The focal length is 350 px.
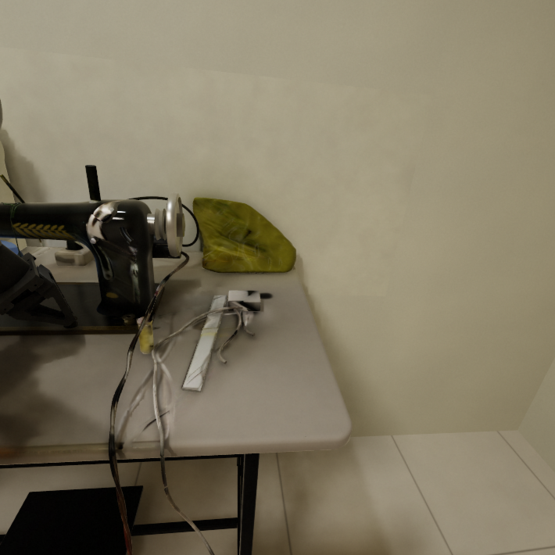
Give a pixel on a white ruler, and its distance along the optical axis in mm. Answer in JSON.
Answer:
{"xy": [199, 359], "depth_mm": 523}

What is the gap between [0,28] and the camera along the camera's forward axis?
70.4 cm

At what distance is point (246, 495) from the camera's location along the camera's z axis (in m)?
0.558

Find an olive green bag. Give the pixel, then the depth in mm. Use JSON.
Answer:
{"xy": [231, 248], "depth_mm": 852}

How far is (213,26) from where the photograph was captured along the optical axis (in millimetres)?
734

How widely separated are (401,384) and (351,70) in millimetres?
983

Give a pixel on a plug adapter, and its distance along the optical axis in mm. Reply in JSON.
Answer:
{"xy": [243, 300], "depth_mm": 661}

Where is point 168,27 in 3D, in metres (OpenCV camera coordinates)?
(-0.223, -0.509, 0.727)

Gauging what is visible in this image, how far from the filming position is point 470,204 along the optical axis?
95.2 cm

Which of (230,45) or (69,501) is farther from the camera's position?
(69,501)

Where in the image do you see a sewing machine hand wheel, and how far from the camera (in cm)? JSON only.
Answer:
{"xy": [162, 220], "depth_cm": 57.4}

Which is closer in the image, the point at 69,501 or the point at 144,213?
the point at 144,213

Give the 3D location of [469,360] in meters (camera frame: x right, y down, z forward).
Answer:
(0.671, 0.293, 1.195)

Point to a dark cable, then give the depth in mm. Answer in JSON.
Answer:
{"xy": [113, 409], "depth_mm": 396}

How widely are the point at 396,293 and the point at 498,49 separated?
643 mm

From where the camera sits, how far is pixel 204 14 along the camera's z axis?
724 millimetres

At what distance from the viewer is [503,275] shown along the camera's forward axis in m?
1.061

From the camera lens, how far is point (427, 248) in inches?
39.24

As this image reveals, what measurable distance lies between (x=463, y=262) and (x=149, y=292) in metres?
0.883

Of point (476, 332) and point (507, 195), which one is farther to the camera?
point (476, 332)

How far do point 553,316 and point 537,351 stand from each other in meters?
0.142

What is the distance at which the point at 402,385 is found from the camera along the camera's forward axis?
1.213 meters
